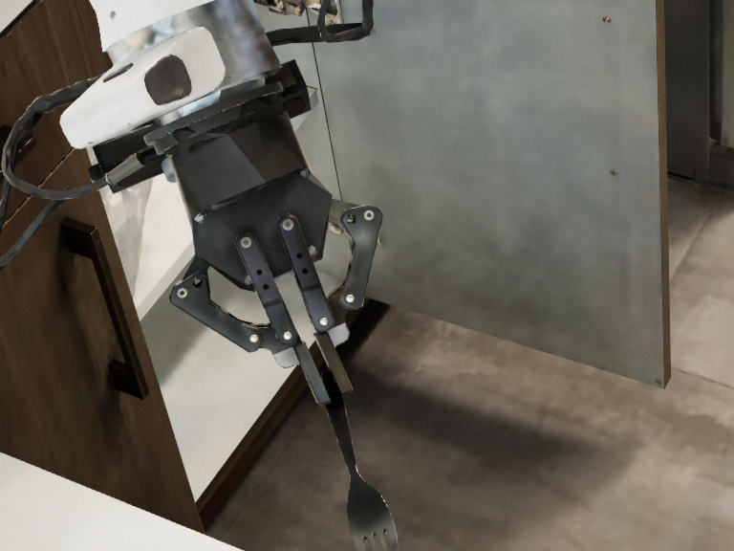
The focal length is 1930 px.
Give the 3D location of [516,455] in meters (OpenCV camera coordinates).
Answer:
(0.170, 0.205, 2.202)

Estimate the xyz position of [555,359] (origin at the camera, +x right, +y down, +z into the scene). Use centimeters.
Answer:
(22.4, 9.9, 229.6)

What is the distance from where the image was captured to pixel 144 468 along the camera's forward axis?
189.9 cm

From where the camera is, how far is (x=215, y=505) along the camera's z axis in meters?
2.20

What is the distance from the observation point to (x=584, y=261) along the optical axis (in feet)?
6.65

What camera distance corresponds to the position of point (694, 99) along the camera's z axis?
236.9 cm

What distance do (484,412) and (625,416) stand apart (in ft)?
0.54

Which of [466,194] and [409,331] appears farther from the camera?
[409,331]

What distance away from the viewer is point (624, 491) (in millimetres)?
2148

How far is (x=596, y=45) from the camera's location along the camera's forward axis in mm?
1804

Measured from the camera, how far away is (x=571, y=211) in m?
1.98

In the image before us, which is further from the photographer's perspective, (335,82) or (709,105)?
(709,105)

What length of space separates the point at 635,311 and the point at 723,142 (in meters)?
0.43

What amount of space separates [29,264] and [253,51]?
0.62 metres

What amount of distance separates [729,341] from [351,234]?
4.187 feet

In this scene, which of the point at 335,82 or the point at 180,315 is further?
the point at 180,315

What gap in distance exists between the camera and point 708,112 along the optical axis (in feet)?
7.78

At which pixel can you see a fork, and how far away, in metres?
(369,508), 1.049 metres
